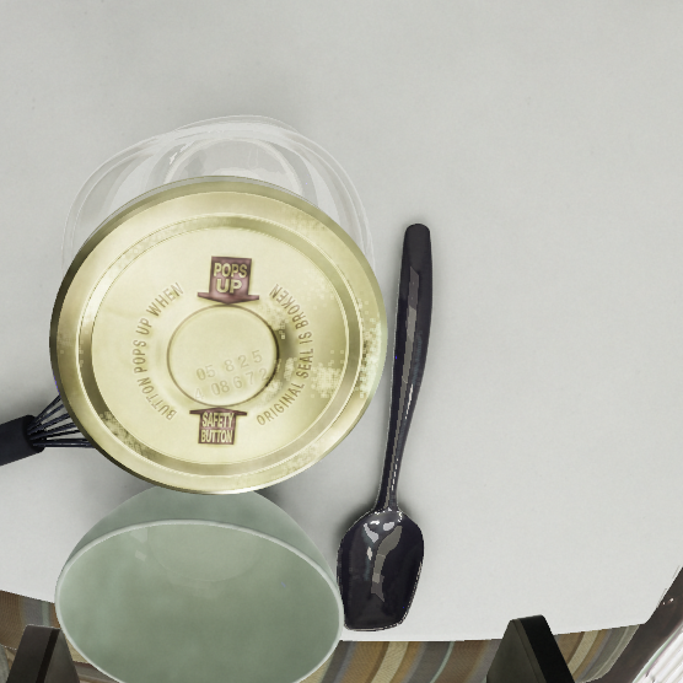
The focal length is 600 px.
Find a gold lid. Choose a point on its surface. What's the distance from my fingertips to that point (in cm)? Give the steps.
Where the fingertips would meet: pixel (285, 621), depth: about 11.0 cm
Gold lid: pixel (232, 376), depth: about 11.5 cm
Forward = object depth - fingertip depth = 11.5 - 11.0 = 0.5 cm
Right of the fingertips: about -1.1 cm
Down from the fingertips: about -5.1 cm
Total distance = sqrt(forward^2 + right^2 + down^2) = sqrt(0.5^2 + (-1.1)^2 + (-5.1)^2) = 5.2 cm
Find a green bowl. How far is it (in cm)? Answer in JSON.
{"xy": [129, 592], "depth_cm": 32.8}
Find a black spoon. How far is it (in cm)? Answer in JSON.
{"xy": [369, 553], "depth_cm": 34.1}
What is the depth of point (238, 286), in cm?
11.0
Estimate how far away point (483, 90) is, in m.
0.263
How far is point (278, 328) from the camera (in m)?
0.113
